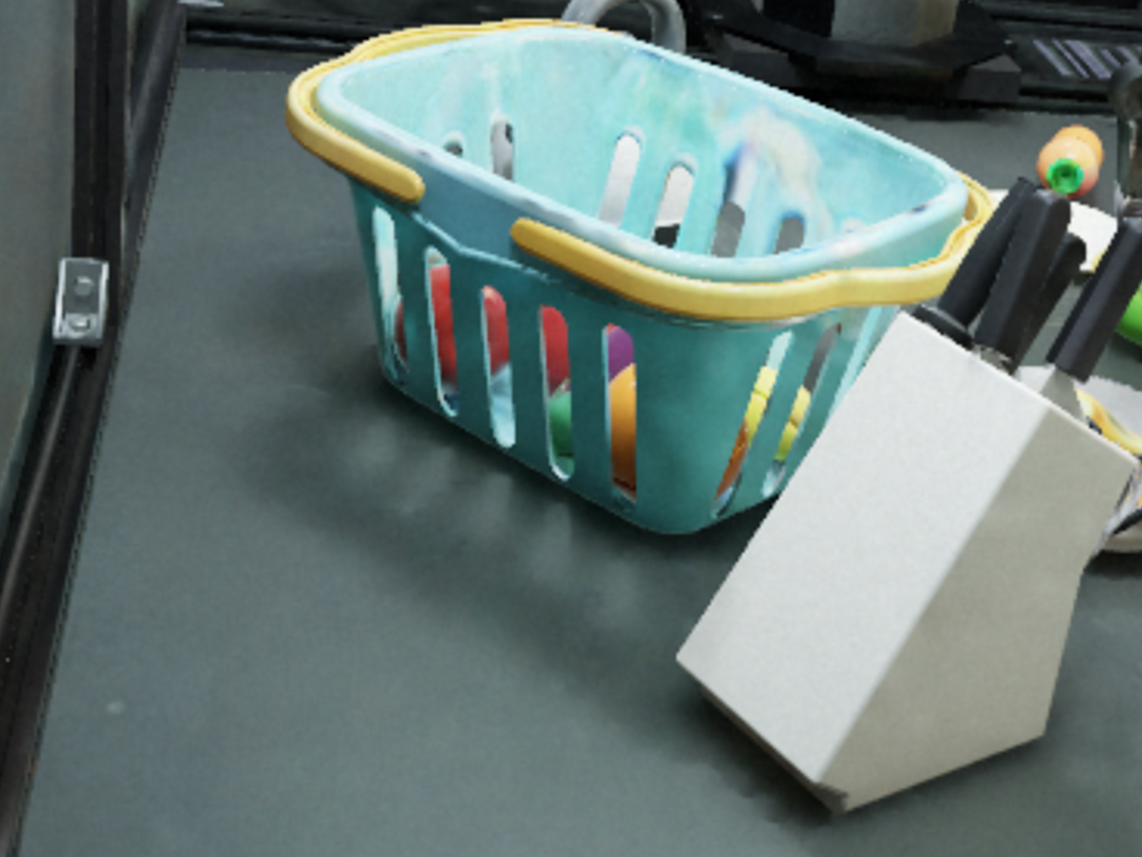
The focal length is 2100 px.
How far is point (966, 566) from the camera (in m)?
0.644
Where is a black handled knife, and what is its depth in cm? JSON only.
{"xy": [1121, 274], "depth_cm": 64.3}
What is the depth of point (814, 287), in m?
0.715
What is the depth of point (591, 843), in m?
0.635
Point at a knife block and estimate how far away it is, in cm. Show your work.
Pixel: (808, 644)
Opposite edges: (801, 785), (1051, 401)
Size in pixels = sqrt((1051 - 801)^2 + (785 - 401)^2) = 458 px
Actual size: about 14.0 cm
Distance from the camera = focal length * actual size / size in pixels = 2100 * 14.0 / 458 = 64.2 cm
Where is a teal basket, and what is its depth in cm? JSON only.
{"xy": [367, 97], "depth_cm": 86.2}
